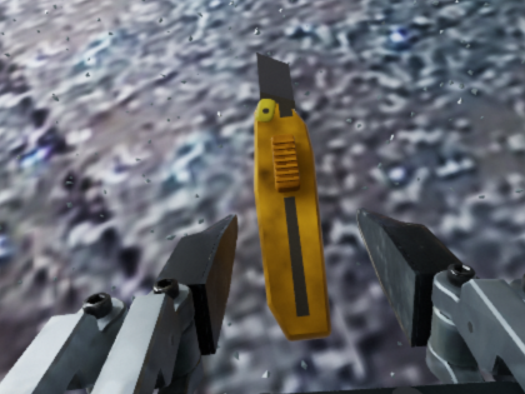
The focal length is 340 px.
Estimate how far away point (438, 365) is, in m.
0.07
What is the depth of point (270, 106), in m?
0.16
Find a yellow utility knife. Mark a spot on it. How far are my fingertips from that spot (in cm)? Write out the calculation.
Where the fingertips would meet: pixel (296, 217), depth ≈ 13.8 cm
Yellow utility knife: pixel (298, 225), depth ≈ 13.0 cm
Forward = object depth - fingertip depth = 13.0 - 13.8 = -0.8 cm
Right of the fingertips ≈ 0.0 cm
Down from the fingertips ≈ 0.3 cm
Total distance = √(forward² + right² + down²) = √((-0.8)² + 0.0² + 0.3²) = 0.9 cm
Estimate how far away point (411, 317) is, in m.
0.08
